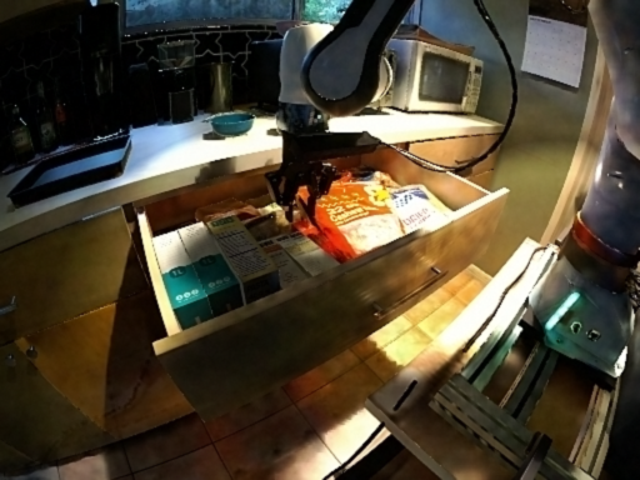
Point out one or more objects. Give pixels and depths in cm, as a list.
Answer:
- coffee grinder (171,80): 75.1 cm
- metallic canister (219,101): 92.5 cm
- black tray (61,165): 55.8 cm

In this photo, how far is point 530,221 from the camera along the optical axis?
51.24 inches

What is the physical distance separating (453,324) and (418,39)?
104.3 cm

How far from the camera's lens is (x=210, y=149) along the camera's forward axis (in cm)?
60.1

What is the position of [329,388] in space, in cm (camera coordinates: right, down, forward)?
(3.8, 59.7, 109.9)

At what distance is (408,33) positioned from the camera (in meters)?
0.923

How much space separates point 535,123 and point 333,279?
1420 millimetres

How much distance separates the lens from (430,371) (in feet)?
1.184

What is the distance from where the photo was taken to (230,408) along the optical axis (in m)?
0.383

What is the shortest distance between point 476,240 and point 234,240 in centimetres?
53.5

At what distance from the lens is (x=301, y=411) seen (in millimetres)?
1006

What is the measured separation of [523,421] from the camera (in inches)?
9.68

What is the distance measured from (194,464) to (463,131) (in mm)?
1599

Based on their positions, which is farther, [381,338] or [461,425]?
[381,338]

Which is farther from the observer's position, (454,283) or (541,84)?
(454,283)

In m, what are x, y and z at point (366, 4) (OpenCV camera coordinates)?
(0.053, -0.266, 0.260)

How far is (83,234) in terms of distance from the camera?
0.436m

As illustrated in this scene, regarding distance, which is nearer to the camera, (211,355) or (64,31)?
(211,355)
